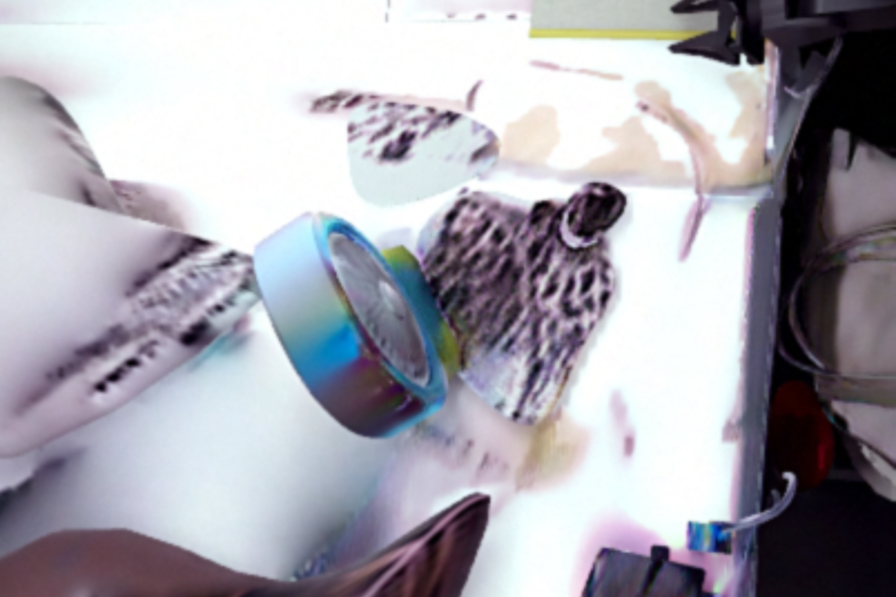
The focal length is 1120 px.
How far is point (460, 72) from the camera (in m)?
1.427
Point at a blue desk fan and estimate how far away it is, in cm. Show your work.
Pixel: (391, 375)
Edges: (303, 211), (411, 427)
Span in the image = sqrt((411 - 303)^2 + (427 - 211)^2) = 241 px
Physical span ≈ 26.1 cm
Distance = focal length * physical span / span in the image = 1120 * 26.1 / 241 = 121.3 cm
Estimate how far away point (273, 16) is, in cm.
152.0
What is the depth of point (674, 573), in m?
1.189
